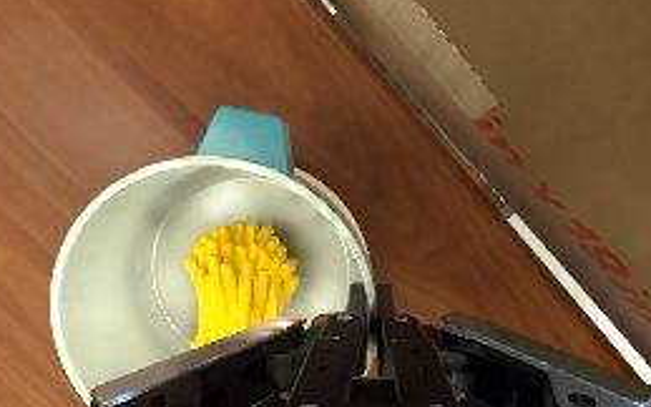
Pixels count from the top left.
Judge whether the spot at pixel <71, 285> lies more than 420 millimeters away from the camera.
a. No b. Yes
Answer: a
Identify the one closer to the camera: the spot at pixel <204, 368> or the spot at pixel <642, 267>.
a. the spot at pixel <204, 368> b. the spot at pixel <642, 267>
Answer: a
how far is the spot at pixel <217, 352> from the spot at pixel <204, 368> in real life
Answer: 5 millimeters
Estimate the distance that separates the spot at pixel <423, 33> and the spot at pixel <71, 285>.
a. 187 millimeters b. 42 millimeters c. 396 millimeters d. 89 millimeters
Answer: a
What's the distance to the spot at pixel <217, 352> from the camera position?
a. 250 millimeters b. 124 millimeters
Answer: b
